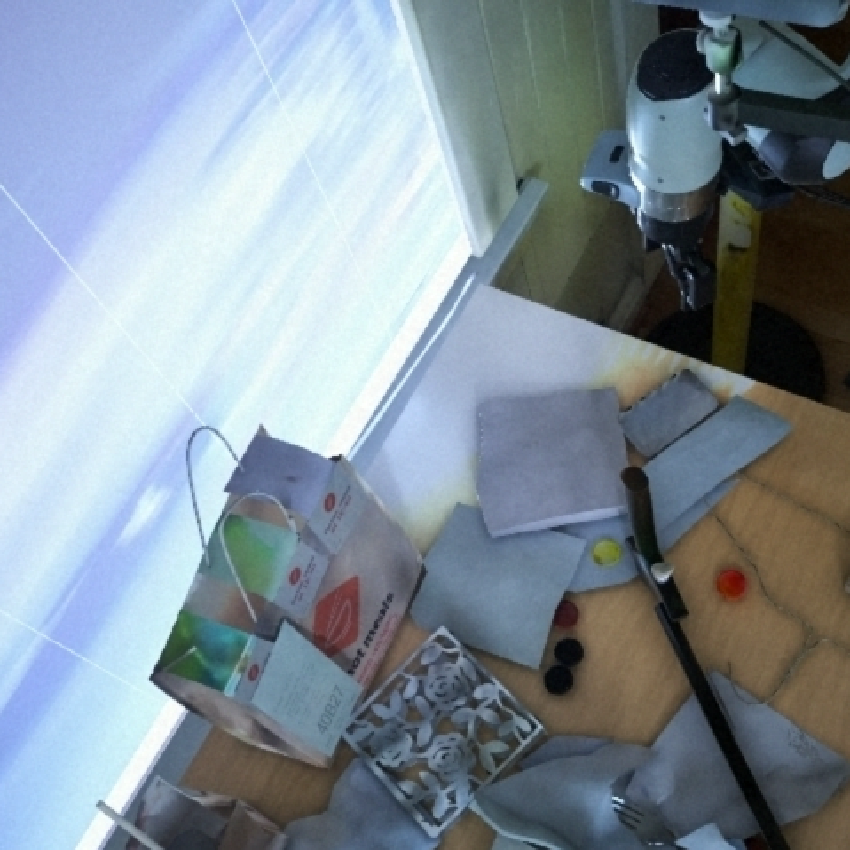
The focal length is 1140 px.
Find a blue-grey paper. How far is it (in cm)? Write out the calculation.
Location: (717, 460)
Edges: (679, 440), (728, 491)
Size in the image = sqrt((728 - 679)^2 + (491 - 440)^2) = 71 px
Actual size: about 8.0 cm
Distance from the camera = focal length * actual size / size in the image = 1140 * 8.0 / 71 = 128.5 cm
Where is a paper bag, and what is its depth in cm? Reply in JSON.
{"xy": [281, 675], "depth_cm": 104.6}
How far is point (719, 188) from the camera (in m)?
1.086
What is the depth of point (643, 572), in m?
1.223
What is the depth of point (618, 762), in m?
1.118
